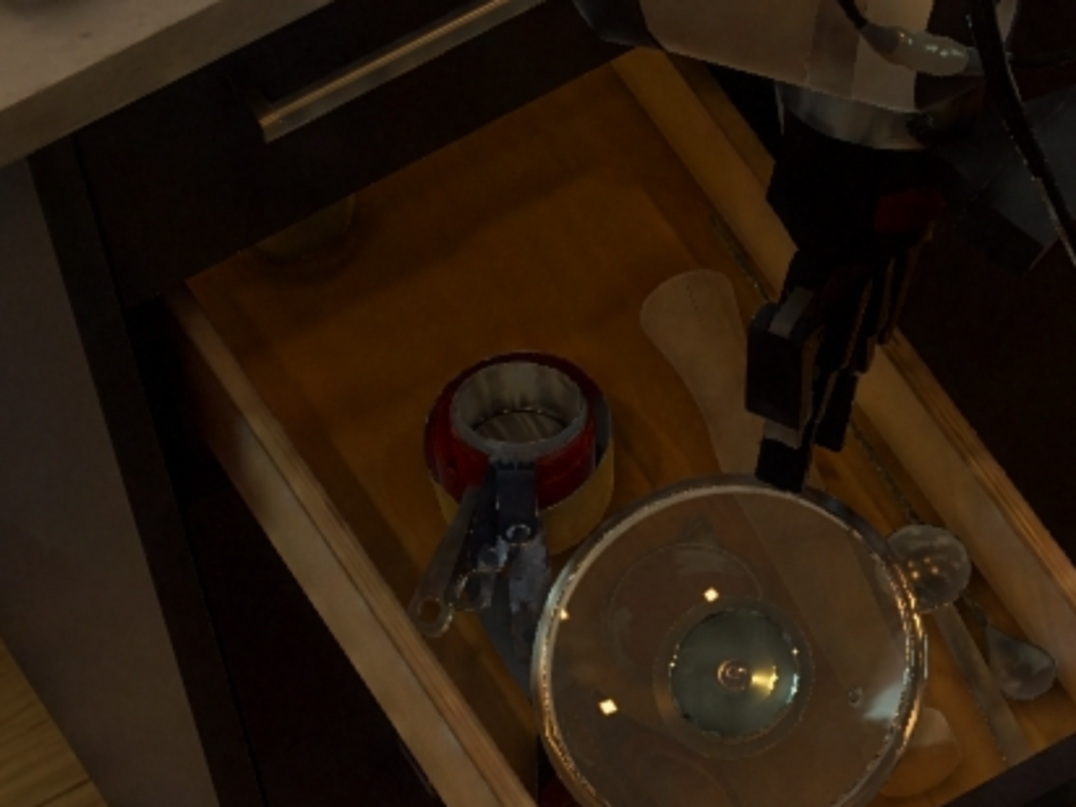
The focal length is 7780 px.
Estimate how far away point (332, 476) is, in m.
3.513
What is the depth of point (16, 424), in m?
3.740
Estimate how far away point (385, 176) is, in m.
3.456
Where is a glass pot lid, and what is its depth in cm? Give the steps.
Position in the image: (774, 719)
Opposite edges: (532, 668), (927, 668)
Size in the image = 927 - 532 = 395 px
Actual size ~ 17.3 cm
Depth = focal length * actual size / size in the image = 7780 * 17.3 / 395 = 340.7 cm
